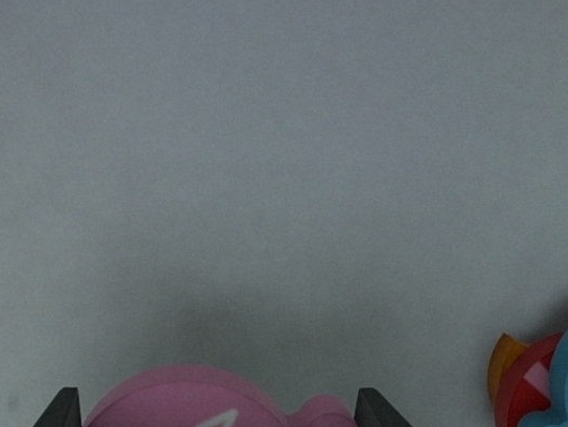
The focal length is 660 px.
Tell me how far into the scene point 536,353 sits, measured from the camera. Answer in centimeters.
Estimated at 20.8 cm.
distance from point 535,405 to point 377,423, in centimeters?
They're about 10.2 cm apart.
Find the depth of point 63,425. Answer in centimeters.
Looks like 11.2 cm.
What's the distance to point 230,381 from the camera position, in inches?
Approximately 5.3 in.
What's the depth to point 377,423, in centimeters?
I'd estimate 12.3 cm.
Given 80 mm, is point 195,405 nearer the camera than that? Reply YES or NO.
NO
